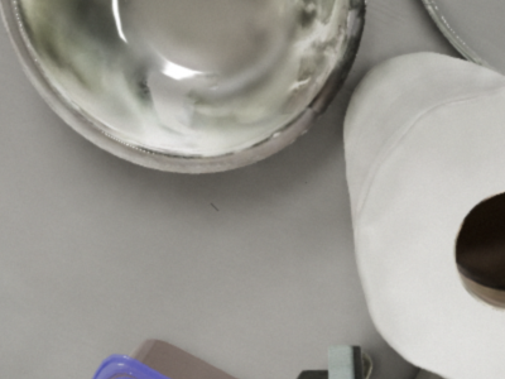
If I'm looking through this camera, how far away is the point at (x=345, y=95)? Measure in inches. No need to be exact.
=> 20 inches.
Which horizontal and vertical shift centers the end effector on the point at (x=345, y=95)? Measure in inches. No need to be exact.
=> 1 inch to the left, 1 inch up.
